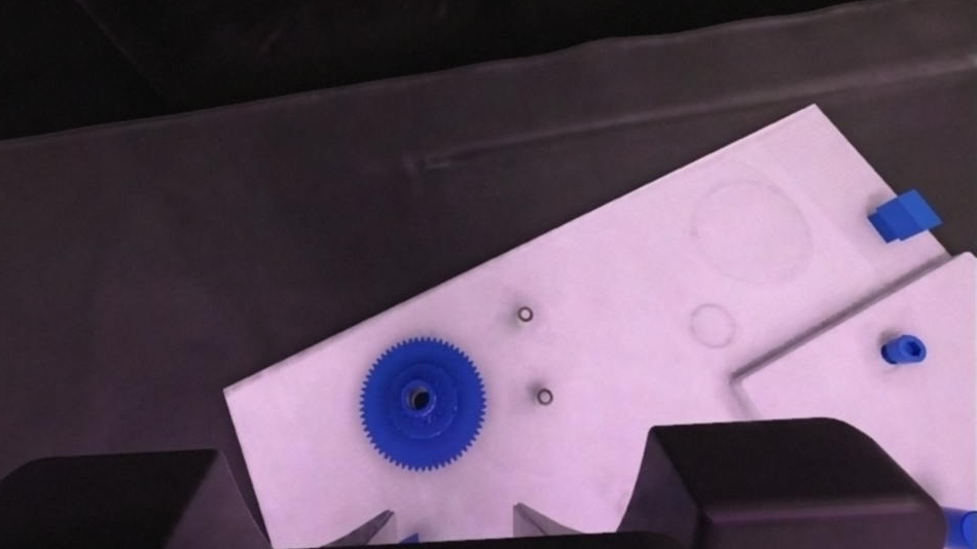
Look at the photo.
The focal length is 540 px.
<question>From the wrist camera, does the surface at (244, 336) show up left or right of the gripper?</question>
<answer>left</answer>
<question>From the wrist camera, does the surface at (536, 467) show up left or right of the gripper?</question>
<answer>right</answer>
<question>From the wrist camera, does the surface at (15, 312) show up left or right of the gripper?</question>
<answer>left</answer>
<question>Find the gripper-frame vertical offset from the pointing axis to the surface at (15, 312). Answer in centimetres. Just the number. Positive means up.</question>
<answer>-2.8</answer>
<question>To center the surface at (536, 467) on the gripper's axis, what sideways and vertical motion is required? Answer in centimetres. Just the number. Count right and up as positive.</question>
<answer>4.2, -7.7</answer>
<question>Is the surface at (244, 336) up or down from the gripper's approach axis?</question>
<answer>down</answer>
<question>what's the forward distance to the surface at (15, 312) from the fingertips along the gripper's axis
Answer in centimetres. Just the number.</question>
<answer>15.9</answer>
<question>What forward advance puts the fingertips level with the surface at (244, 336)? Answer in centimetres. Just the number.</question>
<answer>14.5</answer>
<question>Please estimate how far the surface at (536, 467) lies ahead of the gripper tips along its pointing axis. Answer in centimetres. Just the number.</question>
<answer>9.2</answer>
